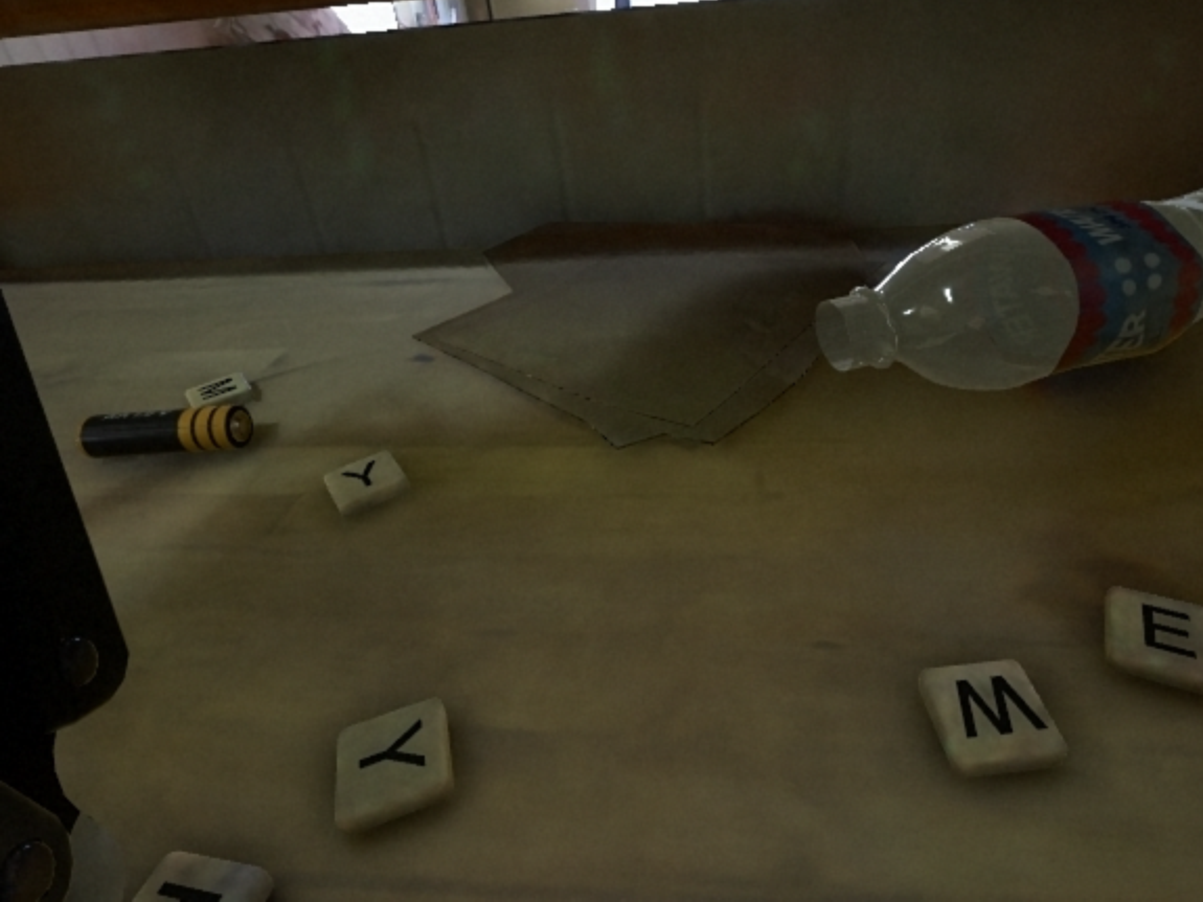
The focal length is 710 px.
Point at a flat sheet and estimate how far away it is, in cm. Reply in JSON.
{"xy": [593, 312], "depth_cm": 29.2}
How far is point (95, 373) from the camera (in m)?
0.29
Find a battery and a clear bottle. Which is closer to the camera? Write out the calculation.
Battery: pixel (206, 432), depth ≈ 22.1 cm
Clear bottle: pixel (942, 298), depth ≈ 19.9 cm
Comparison: 19.9 < 22.1
Closer: clear bottle
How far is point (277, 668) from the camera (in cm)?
15.3
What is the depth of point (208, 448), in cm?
22.5
